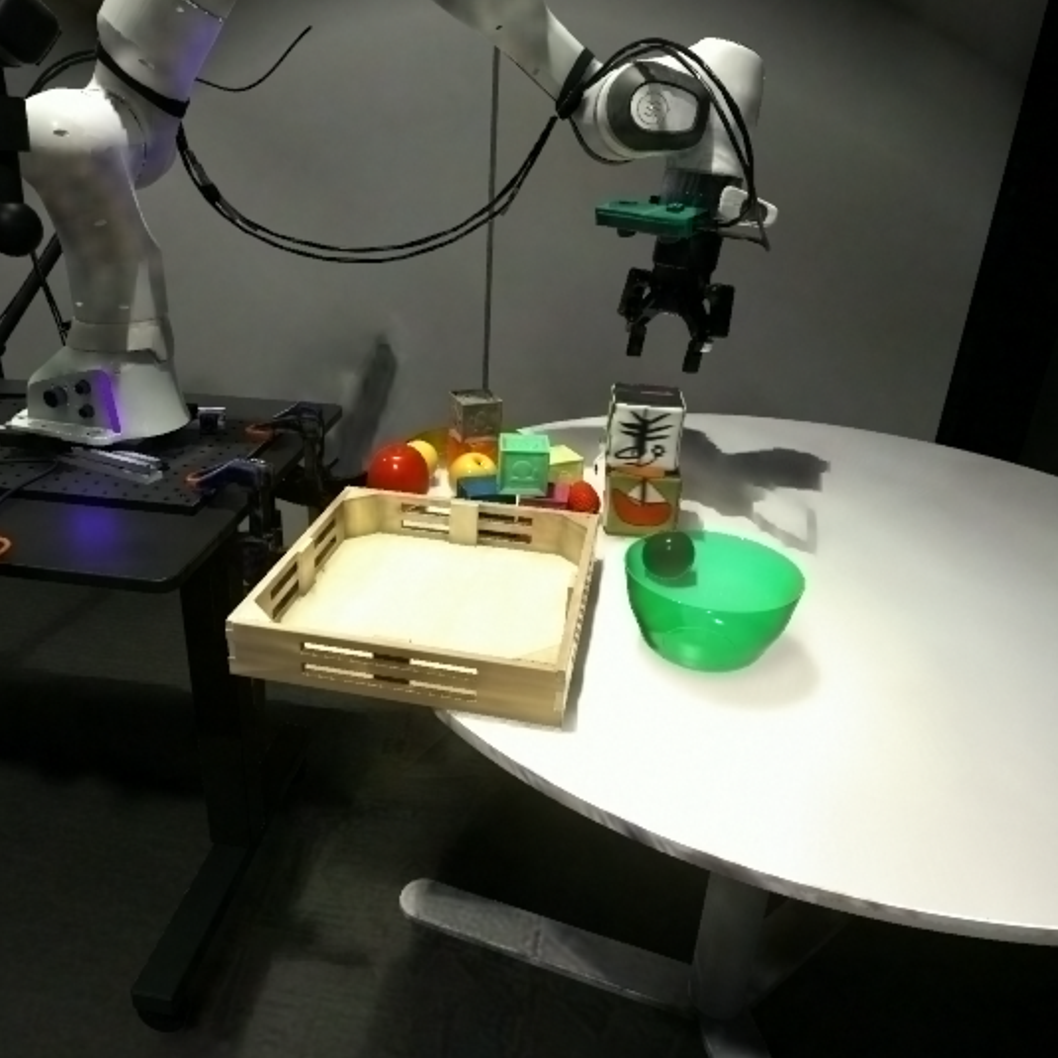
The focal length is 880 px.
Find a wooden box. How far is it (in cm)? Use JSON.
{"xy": [485, 641], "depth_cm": 79.8}
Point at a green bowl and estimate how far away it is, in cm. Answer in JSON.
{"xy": [695, 610], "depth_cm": 70.5}
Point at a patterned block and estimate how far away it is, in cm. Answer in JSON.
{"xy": [629, 507], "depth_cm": 99.0}
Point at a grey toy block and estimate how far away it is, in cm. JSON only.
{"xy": [465, 410], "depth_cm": 110.5}
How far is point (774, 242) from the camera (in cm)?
180.5
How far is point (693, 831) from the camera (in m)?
0.60
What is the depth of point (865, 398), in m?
1.90
